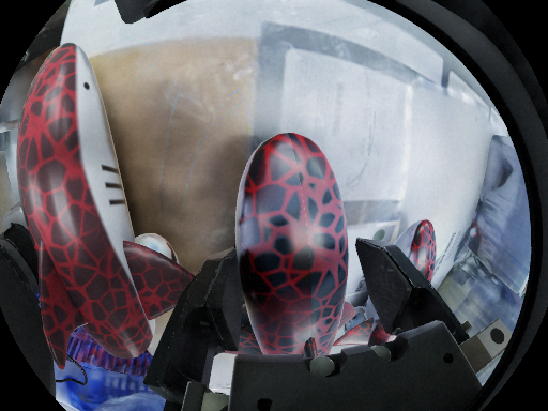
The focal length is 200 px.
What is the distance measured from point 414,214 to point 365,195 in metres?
0.073

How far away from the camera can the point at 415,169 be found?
0.135m

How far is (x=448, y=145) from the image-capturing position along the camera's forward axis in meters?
0.135

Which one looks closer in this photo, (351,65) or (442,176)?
(351,65)

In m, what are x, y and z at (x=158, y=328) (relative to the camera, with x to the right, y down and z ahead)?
(-0.111, 0.118, 0.147)

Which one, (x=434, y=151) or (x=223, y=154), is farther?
(x=434, y=151)

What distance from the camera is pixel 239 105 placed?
9.2 centimetres

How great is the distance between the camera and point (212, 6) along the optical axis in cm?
6.4

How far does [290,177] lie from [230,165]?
0.163 ft

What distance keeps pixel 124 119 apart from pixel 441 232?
0.316m

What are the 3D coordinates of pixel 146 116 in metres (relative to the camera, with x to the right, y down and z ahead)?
(-0.066, -0.046, 0.082)

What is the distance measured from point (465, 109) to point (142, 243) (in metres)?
0.293

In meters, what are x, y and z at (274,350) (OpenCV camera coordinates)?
(0.000, 0.073, 0.084)

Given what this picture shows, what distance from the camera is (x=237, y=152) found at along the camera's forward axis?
0.335 ft

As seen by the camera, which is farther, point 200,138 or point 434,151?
point 434,151

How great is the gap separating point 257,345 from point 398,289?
0.100 metres

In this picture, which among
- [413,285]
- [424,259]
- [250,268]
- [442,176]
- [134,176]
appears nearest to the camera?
[413,285]

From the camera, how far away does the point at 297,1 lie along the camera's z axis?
7.0 cm

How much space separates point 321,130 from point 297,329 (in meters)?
0.103

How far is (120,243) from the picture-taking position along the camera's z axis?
7.1cm

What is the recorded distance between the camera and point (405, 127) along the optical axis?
11.8cm

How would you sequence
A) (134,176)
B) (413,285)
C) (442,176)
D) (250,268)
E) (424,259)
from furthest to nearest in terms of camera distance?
(442,176) → (424,259) → (134,176) → (250,268) → (413,285)

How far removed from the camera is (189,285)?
0.067 metres
